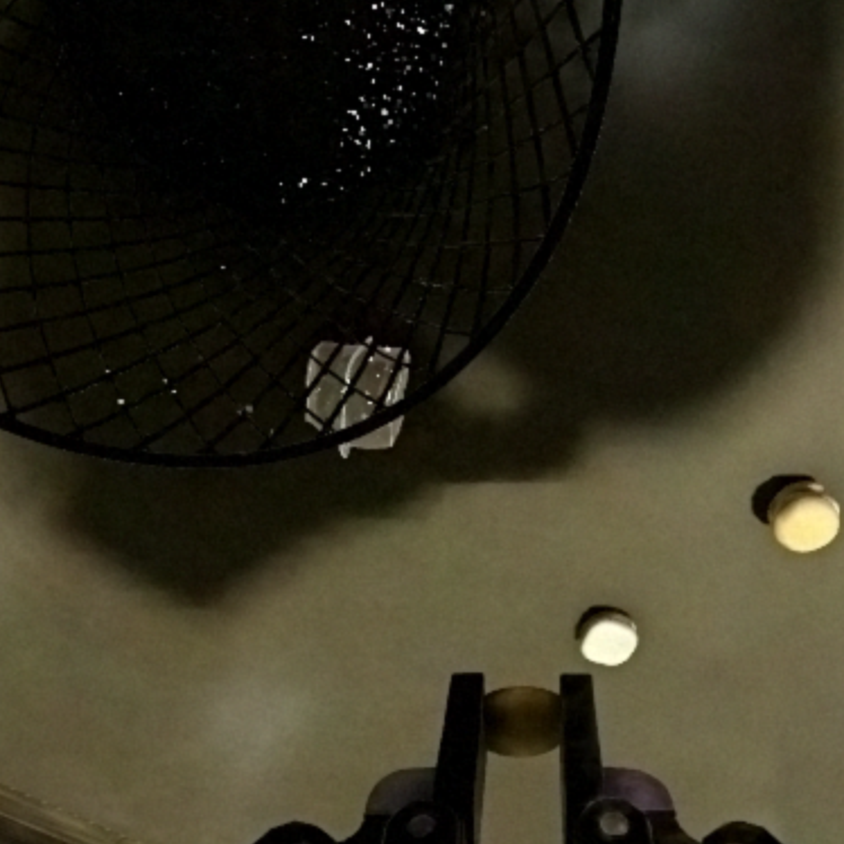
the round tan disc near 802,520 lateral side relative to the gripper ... right
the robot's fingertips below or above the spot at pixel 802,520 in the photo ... below
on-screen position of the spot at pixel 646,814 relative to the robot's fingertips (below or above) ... below
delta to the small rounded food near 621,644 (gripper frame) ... right 4.1 cm; down 7.5 cm; forward 13.8 cm
